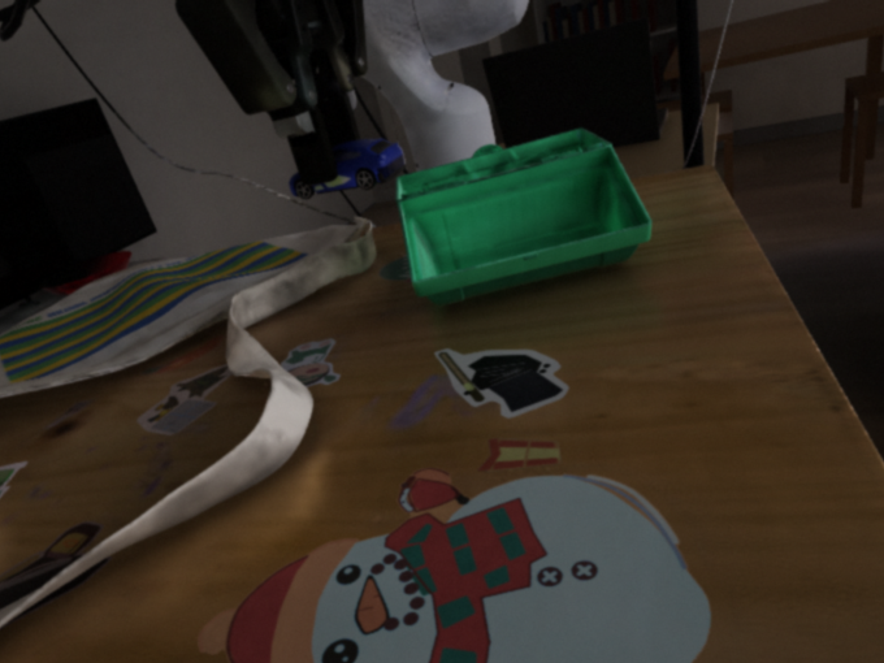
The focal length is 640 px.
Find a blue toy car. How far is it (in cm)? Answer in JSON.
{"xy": [355, 165], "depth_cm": 34.5}
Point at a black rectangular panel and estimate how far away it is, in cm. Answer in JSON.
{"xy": [566, 87], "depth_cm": 144.9}
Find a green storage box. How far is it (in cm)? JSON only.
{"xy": [489, 222], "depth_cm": 41.8}
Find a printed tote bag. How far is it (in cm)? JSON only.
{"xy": [77, 347], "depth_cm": 50.9}
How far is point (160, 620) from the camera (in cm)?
22.2
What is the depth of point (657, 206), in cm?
45.7
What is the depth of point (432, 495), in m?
0.242
